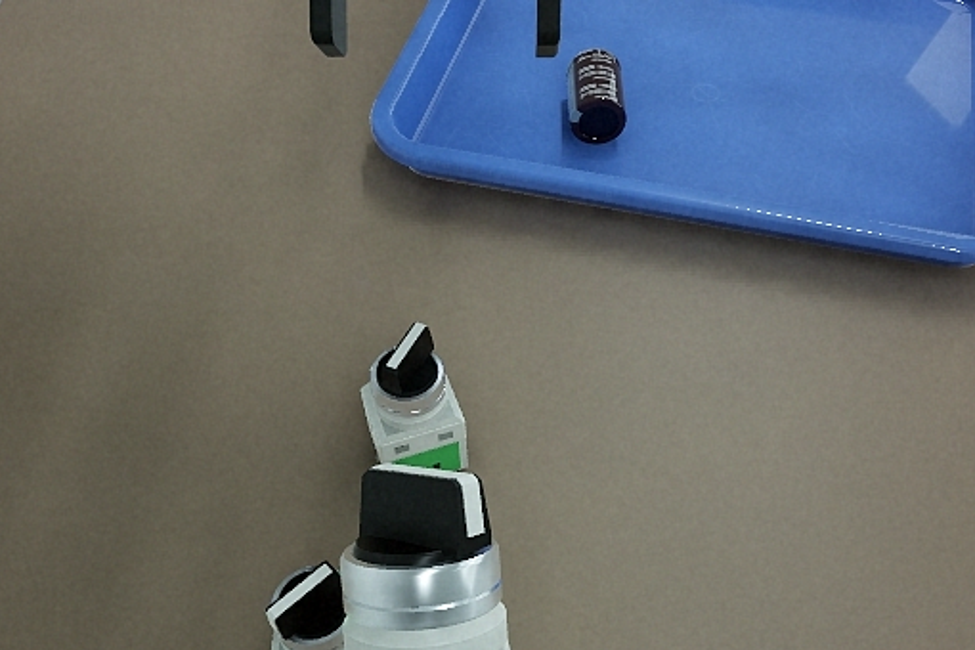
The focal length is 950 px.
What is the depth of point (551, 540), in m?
0.382
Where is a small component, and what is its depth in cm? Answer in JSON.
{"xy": [587, 90], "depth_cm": 49.4}
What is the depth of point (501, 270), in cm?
46.6
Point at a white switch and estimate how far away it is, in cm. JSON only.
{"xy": [446, 624], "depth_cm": 15.8}
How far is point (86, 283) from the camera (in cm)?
47.0
